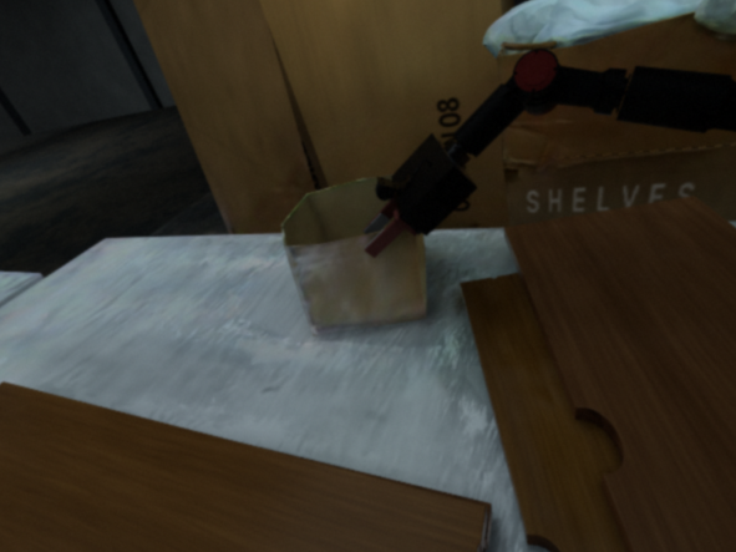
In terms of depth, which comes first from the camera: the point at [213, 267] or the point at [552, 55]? The point at [552, 55].
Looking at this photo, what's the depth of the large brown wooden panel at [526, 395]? About 50.3 cm.
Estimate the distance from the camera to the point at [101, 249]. About 130.1 cm.
